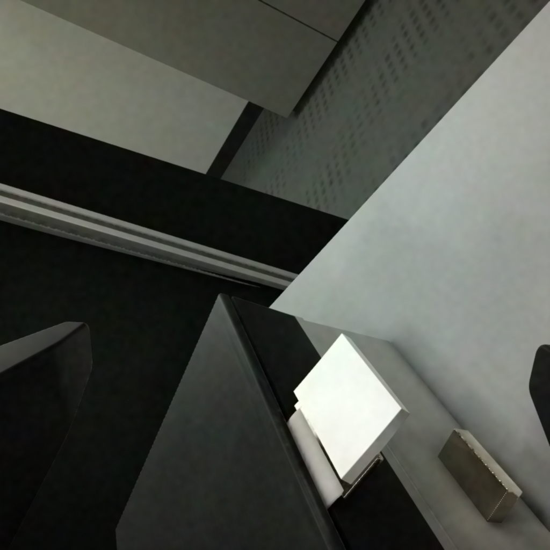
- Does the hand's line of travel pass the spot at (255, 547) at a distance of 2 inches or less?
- No.
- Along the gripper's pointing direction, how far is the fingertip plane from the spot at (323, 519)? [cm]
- The spot at (323, 519) is 3.9 centimeters ahead.
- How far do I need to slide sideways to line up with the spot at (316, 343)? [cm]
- Estimate: 1.1 centimeters right.
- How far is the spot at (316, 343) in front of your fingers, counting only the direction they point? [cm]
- Approx. 17.1 centimeters.
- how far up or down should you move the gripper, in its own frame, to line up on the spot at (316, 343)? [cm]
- Move the gripper 8.6 centimeters down.
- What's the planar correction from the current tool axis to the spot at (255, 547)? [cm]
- The gripper should go 1.5 centimeters left and 10.9 centimeters down.
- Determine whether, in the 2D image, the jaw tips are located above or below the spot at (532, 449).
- In the 2D image, the jaw tips are above the spot at (532, 449).
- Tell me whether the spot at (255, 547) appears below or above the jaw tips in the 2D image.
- The spot at (255, 547) appears below the jaw tips in the 2D image.
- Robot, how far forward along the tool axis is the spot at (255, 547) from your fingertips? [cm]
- 5.6 centimeters.
